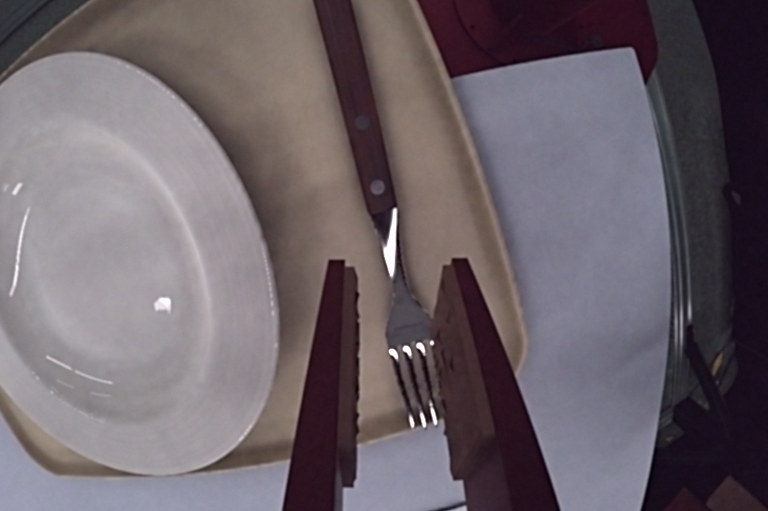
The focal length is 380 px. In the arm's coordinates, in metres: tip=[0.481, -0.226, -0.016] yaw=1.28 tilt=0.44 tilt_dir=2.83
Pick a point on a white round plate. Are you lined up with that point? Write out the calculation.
White round plate: pixel (106, 221)
Spot straight below the gripper: (378, 235)
Gap right in the picture ≈ -0.130 m
Gap up in the picture ≈ 0.007 m
Picture right, in the arm's axes = (cos(yaw), sin(yaw)) = (cos(1.28), sin(1.28)) = (0.287, 0.958)
Picture up, in the arm's axes = (-sin(yaw), cos(yaw)) = (-0.958, 0.287)
Move = gap right × picture right + gap up × picture up = -0.130 × (0.287, 0.958) + 0.007 × (-0.958, 0.287) = (-0.044, -0.123) m
New position = tip + move = (0.481, -0.226) + (-0.044, -0.123) = (0.437, -0.349) m
Length of the move = √((-0.044)² + (-0.123)²) = 0.131 m
Lined up (within 0.02 m)? 0.131 ≥ 0.02, so no
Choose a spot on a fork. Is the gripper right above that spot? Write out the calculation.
Fork: pixel (363, 135)
Spot straight below the gripper: (378, 235)
Gap right in the picture ≈ -0.007 m
Gap up in the picture ≈ 0.042 m
Picture right, in the arm's axes = (cos(yaw), sin(yaw)) = (cos(1.28), sin(1.28)) = (0.287, 0.958)
Picture up, in the arm's axes = (-sin(yaw), cos(yaw)) = (-0.958, 0.287)
Move = gap right × picture right + gap up × picture up = -0.007 × (0.287, 0.958) + 0.042 × (-0.958, 0.287) = (-0.042, 0.005) m
New position = tip + move = (0.481, -0.226) + (-0.042, 0.005) = (0.439, -0.221) m
Length of the move = √((-0.042)² + 0.005²) = 0.042 m
Lined up (within 0.02 m)? 0.042 ≥ 0.02, so no
